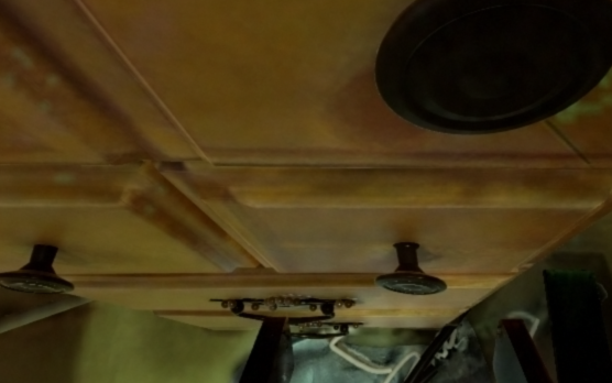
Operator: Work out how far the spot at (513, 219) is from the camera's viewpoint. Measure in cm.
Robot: 15.3 centimetres.
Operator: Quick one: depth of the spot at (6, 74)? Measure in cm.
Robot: 10.2 centimetres.
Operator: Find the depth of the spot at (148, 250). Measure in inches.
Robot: 9.0 inches.
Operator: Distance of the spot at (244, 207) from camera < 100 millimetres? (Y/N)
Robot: N.
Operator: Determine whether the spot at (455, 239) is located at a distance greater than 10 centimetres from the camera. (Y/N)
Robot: Y.
